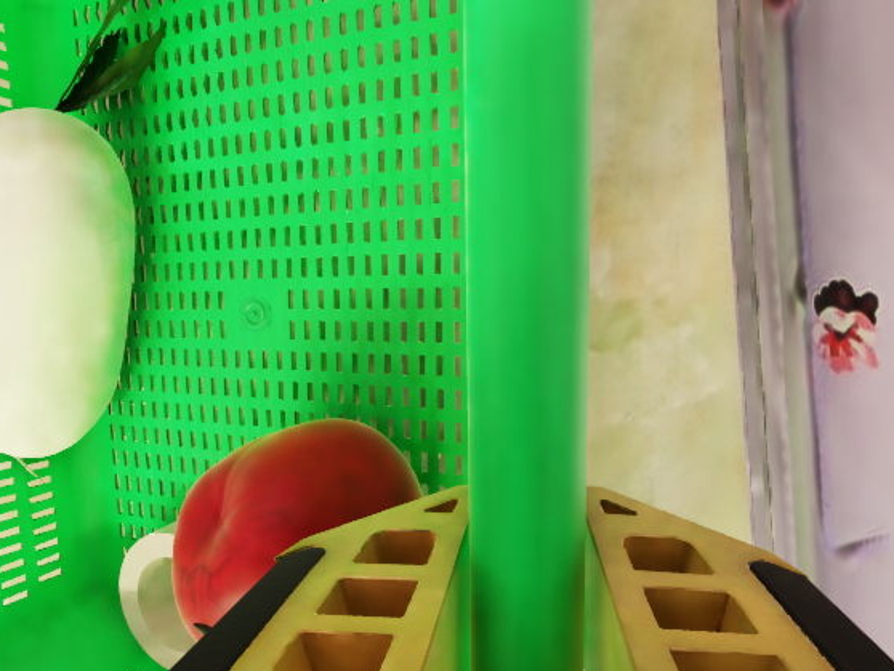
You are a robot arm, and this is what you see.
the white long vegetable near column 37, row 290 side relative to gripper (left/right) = Left
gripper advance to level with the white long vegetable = 6.9 cm
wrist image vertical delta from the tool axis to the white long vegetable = Up 1.5 cm
